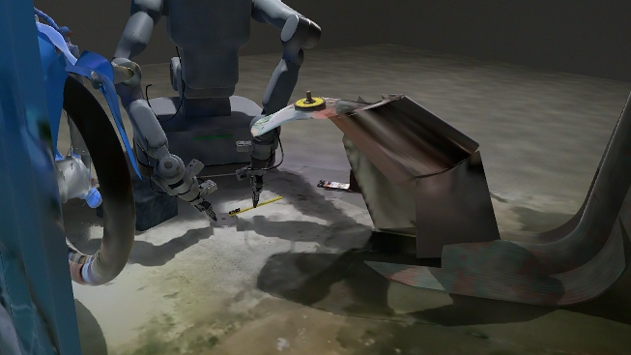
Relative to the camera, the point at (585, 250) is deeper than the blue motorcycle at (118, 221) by 40 cm.
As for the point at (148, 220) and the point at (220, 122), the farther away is the point at (220, 122).
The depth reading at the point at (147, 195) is 193 cm.
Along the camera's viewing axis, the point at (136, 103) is 177 cm out.
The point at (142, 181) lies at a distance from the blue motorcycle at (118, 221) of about 83 cm.
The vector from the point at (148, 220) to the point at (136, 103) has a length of 41 cm.
